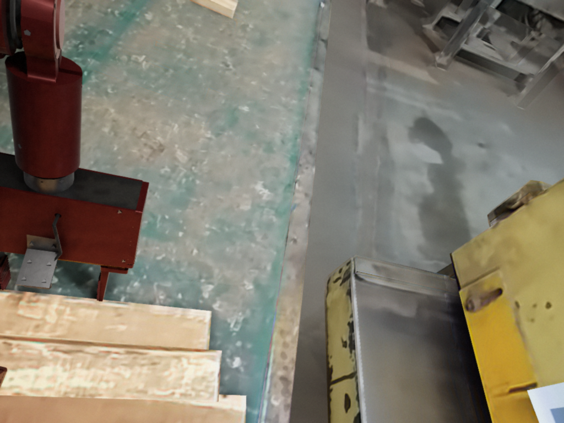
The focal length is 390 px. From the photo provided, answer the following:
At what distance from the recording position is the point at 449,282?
2.259ft

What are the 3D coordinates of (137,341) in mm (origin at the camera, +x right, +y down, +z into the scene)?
(-163, 147, 441)

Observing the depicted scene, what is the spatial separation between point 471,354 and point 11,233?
0.65m

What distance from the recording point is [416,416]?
1.759ft

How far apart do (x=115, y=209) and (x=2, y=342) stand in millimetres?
198

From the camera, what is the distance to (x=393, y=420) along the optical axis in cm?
52.0

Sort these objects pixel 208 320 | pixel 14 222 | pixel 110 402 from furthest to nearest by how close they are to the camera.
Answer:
1. pixel 208 320
2. pixel 110 402
3. pixel 14 222

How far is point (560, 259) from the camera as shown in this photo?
49.5 cm

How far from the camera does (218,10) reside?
887mm

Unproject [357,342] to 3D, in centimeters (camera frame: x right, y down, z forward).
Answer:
(10.9, 19.0, 56.7)

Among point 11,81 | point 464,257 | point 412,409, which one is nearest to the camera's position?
point 11,81

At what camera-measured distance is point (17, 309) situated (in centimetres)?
41.6

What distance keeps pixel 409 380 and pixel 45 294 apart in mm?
488

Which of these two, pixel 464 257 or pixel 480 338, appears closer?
pixel 480 338

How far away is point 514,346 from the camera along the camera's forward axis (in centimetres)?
52.7

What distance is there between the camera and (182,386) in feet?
1.42

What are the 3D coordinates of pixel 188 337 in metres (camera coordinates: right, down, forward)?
(-0.111, 0.150, 0.464)

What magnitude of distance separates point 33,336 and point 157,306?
0.417 ft

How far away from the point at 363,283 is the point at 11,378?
468 mm

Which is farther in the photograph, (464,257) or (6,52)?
(464,257)

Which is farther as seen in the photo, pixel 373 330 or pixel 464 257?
pixel 464 257

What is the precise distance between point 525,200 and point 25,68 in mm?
613

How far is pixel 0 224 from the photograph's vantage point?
34.2 centimetres
